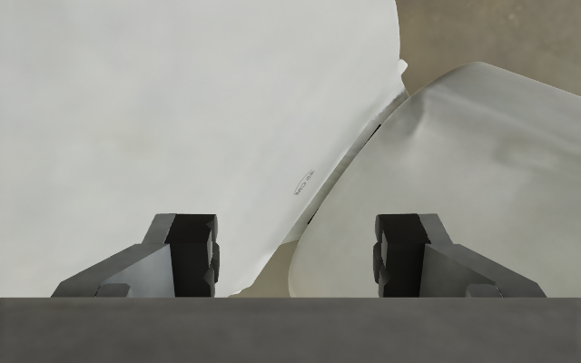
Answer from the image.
depth from camera for pixel (358, 272)
Give it in cm. Digits only.
57.1
Say whether pixel (482, 173) is located less than 70cm from the camera that shot this. Return a boolean.
true
Of the two, pixel (560, 160) and pixel (401, 290), which one is farther back?
pixel (560, 160)
Please report the distance between the lens and pixel (250, 165). Give it in cm. Digits only.
38.8
